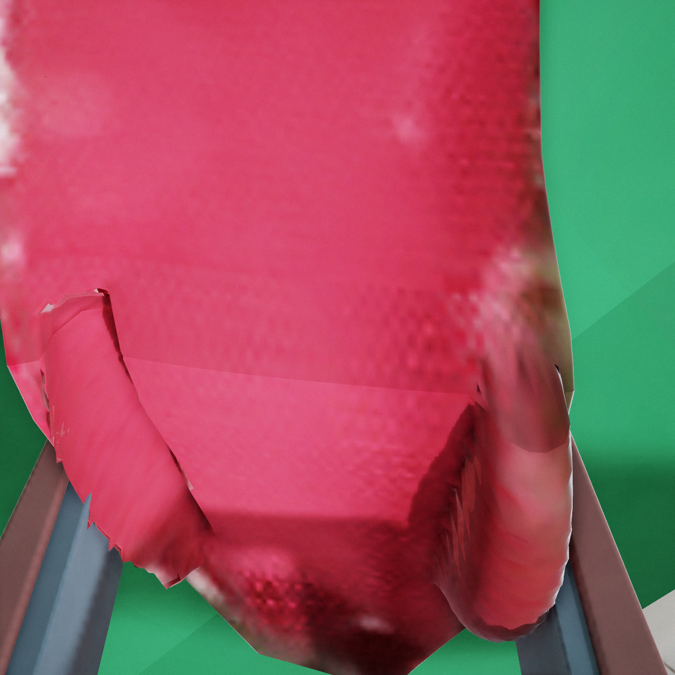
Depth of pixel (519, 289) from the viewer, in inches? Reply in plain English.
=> The z-distance from the camera to pixel (519, 289) is 3.2 in.
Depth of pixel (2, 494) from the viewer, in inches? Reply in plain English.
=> The z-distance from the camera to pixel (2, 494) is 5.9 in.
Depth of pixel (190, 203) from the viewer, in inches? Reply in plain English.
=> The z-distance from the camera to pixel (190, 203) is 3.4 in.
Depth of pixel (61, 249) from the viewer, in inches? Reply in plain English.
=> The z-distance from the camera to pixel (61, 249) is 3.4 in.
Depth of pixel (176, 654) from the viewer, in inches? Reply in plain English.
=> The z-distance from the camera to pixel (176, 654) is 7.0 in.
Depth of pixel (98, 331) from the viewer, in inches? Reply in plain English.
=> The z-distance from the camera to pixel (98, 331) is 3.7 in.
